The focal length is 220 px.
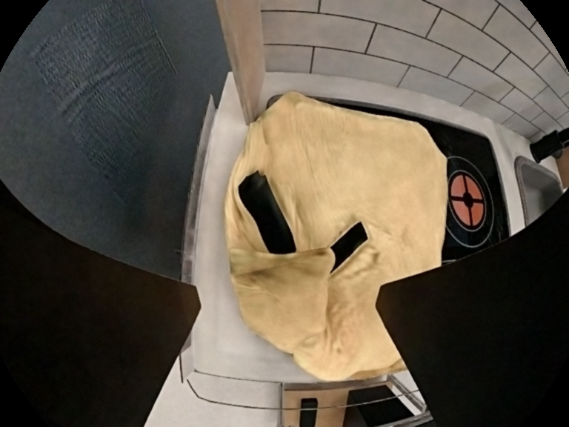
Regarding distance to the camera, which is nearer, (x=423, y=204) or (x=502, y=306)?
(x=502, y=306)

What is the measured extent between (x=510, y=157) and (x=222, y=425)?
1289mm

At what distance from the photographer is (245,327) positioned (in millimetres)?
141

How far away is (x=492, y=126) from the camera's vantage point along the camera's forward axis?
18.9 centimetres

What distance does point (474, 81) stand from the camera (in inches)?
5.73

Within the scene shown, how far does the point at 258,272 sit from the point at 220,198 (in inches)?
2.87

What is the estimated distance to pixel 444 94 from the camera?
18.2 centimetres

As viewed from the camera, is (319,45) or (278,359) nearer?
(278,359)

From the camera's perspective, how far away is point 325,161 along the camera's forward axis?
0.16 m

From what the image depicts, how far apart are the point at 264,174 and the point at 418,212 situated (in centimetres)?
12.3

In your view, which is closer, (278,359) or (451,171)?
(278,359)

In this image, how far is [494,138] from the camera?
0.18 metres

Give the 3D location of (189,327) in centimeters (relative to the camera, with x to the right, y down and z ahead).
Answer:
(-3.5, 4.2, 6.8)

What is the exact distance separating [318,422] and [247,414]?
0.31 meters

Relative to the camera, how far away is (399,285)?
0.06 m

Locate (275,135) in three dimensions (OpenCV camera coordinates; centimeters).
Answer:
(-0.7, -6.1, 16.5)

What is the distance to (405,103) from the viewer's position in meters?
0.19
